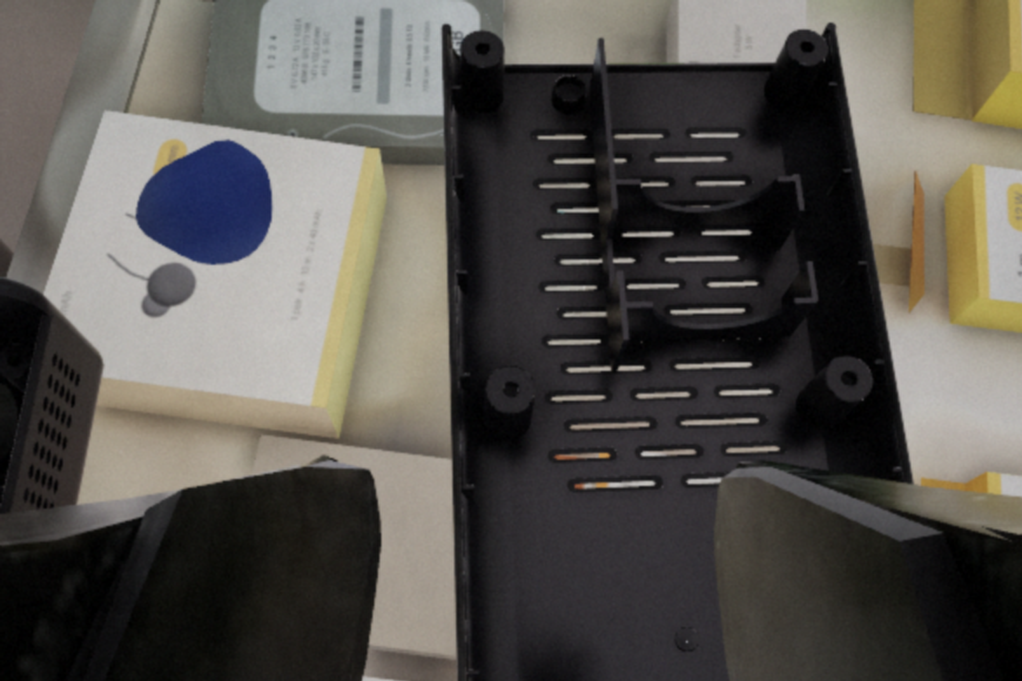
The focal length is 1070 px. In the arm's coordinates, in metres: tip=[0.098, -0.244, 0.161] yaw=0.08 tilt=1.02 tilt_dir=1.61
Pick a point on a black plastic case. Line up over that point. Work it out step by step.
Black plastic case: at (650, 613)
Spot straight below the gripper: (508, 584)
Offset right in the picture ≈ 0.026 m
Offset up in the picture ≈ -0.005 m
Picture right, in the arm's axes = (cos(yaw), sin(yaw)) = (cos(0.08), sin(0.08)) = (0.997, 0.080)
Picture up, in the arm's axes = (-sin(yaw), cos(yaw)) = (-0.080, 0.997)
Move = offset right * picture right + offset up * picture up = 0.026 * (0.997, 0.080) + (-0.005) * (-0.080, 0.997) = (0.026, -0.003) m
Goal = tip + move = (0.098, -0.244) + (0.026, -0.003) = (0.124, -0.247) m
Length of the move = sqrt(0.026^2 + (-0.003)^2) = 0.026 m
Already lined up (within 0.02 m)? 0.026 >= 0.02, so no
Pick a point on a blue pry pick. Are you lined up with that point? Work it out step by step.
Blue pry pick: at (211, 211)
Spot straight below the gripper: (508, 584)
Offset right in the picture ≈ -0.063 m
Offset up in the picture ≈ 0.075 m
Picture right, in the arm's axes = (cos(yaw), sin(yaw)) = (cos(0.08), sin(0.08)) = (0.997, 0.080)
Picture up, in the arm's axes = (-sin(yaw), cos(yaw)) = (-0.080, 0.997)
Move = offset right * picture right + offset up * picture up = -0.063 * (0.997, 0.080) + 0.075 * (-0.080, 0.997) = (-0.069, 0.070) m
Goal = tip + move = (0.098, -0.244) + (-0.069, 0.070) = (0.029, -0.174) m
Length of the move = sqrt((-0.069)^2 + 0.070^2) = 0.098 m
Lined up (within 0.02 m)? 0.098 >= 0.02, so no
